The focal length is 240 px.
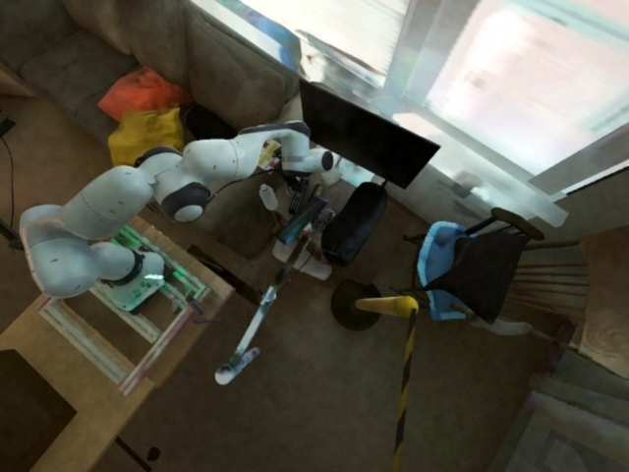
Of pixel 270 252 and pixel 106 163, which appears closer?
pixel 270 252

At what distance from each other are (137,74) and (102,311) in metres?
1.441

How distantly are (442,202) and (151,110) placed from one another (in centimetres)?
184.8

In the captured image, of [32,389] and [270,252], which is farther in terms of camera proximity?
[270,252]

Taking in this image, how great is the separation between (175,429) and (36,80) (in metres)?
2.481

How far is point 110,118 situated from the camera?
5.155 feet

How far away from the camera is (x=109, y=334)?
3.002 feet

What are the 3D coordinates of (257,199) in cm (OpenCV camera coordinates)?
(-27.8, -17.8, 116.6)

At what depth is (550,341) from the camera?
37.48 inches

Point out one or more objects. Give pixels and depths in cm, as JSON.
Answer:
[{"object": "black monitor", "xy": [390, 157], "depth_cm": 99.9}, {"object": "orange pillow", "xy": [155, 94], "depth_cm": 145.0}, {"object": "black bag", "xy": [372, 199], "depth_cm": 107.2}]

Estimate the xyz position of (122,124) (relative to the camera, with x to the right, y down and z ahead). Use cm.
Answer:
(-107.9, -62.6, 135.3)

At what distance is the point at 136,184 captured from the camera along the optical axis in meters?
0.541

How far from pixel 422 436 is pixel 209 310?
5.063 feet

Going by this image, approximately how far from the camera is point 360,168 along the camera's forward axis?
1268 millimetres

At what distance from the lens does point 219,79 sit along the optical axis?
121.6 cm

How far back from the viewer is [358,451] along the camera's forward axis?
1.477 metres

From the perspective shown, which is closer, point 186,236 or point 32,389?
point 32,389

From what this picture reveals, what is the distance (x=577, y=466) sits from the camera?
1125mm
